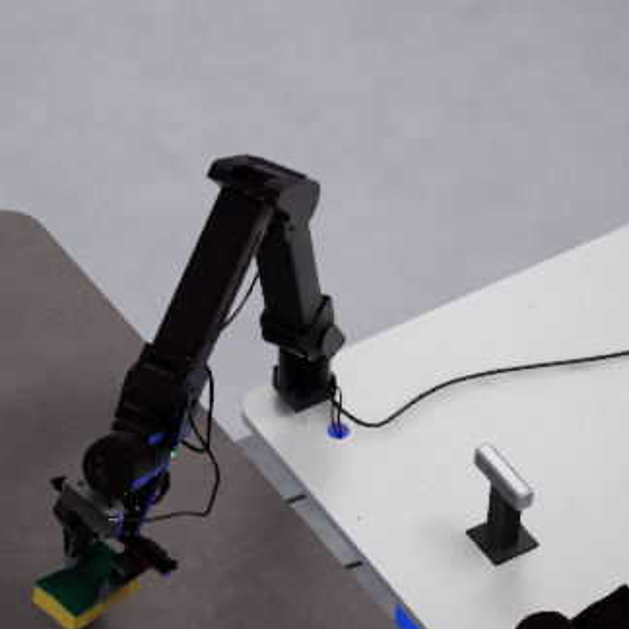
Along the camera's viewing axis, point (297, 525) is 4.32 meters out.
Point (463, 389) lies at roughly 4.49 meters from the camera.
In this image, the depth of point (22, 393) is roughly 4.44 meters.
